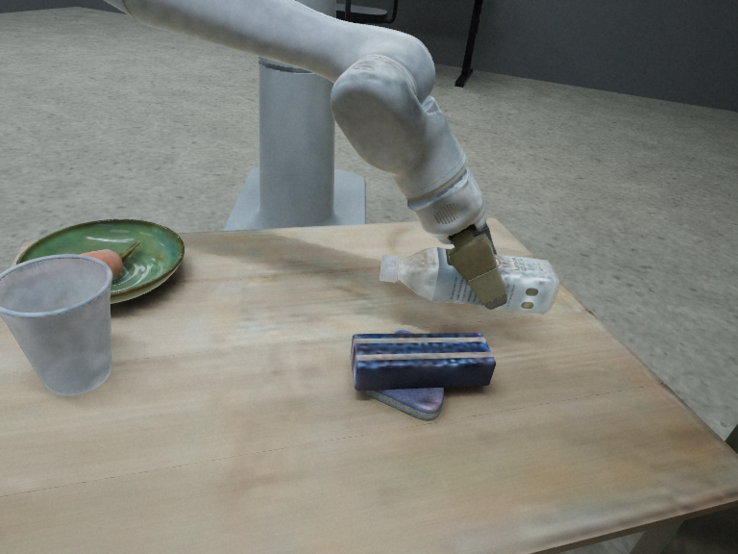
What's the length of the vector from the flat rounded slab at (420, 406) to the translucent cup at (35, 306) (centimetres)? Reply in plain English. Estimated: 41.2 centimeters.
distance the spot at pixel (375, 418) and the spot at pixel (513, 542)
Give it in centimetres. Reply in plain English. Somewhere around 17.4 centimeters.
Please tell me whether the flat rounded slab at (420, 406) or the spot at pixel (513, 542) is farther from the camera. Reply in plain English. The flat rounded slab at (420, 406) is farther.
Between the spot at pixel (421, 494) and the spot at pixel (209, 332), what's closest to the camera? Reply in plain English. That would be the spot at pixel (421, 494).
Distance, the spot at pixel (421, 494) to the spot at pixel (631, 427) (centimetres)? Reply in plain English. Close to 26.4 centimeters.
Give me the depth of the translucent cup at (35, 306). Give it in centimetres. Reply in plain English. It's 51.8 centimeters away.
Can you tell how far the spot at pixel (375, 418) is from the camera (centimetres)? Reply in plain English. I'd estimate 53.5 centimeters.
